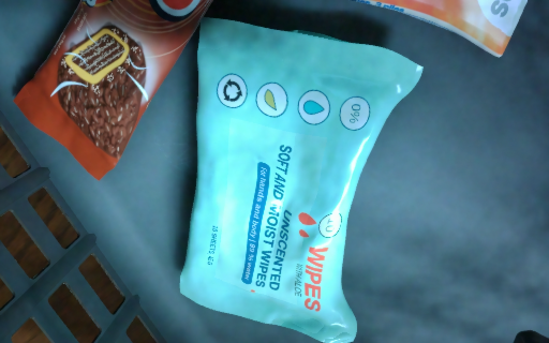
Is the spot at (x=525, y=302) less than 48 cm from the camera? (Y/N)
Y.

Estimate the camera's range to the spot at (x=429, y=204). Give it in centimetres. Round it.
Roughly 23 cm.

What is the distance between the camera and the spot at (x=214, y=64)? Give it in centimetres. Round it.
I'd estimate 20 cm.

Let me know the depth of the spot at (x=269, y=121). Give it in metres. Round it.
Its depth is about 0.20 m.

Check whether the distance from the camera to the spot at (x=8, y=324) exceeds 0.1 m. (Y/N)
Y.

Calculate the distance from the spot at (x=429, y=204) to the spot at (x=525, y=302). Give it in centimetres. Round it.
The distance is about 7 cm.

